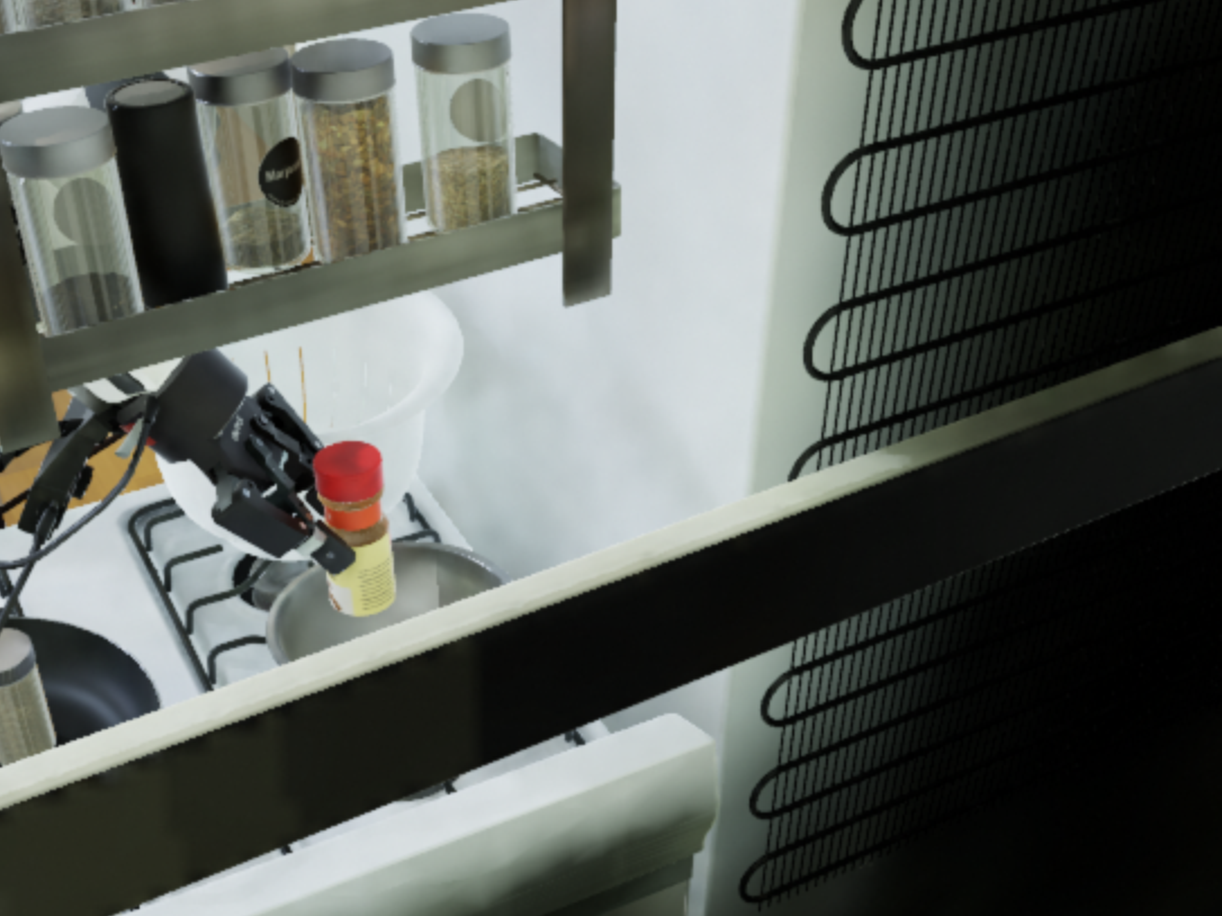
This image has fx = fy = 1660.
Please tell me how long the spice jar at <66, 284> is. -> approximately 2.5 inches
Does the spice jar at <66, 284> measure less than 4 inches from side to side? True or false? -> true
